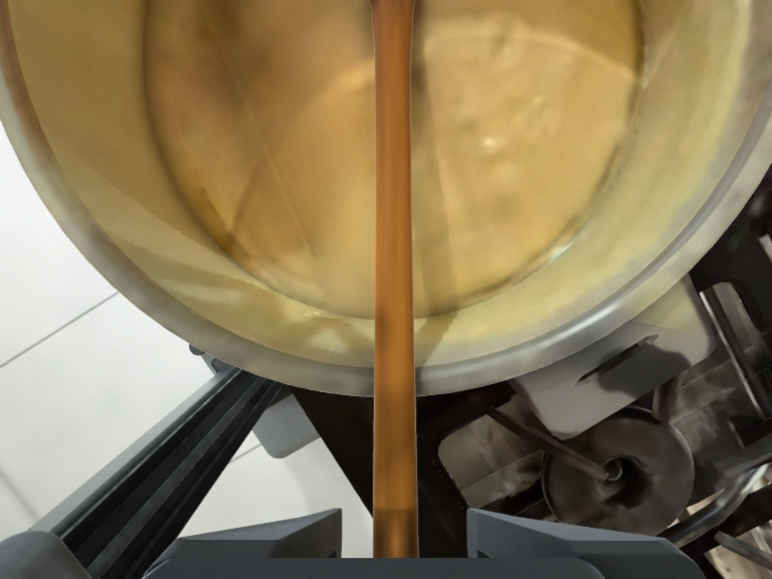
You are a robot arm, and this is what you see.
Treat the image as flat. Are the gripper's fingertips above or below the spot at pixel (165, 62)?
below

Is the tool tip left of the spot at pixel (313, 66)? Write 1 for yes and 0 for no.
0

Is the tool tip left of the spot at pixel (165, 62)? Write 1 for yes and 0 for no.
0

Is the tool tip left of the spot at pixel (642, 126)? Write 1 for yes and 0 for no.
1

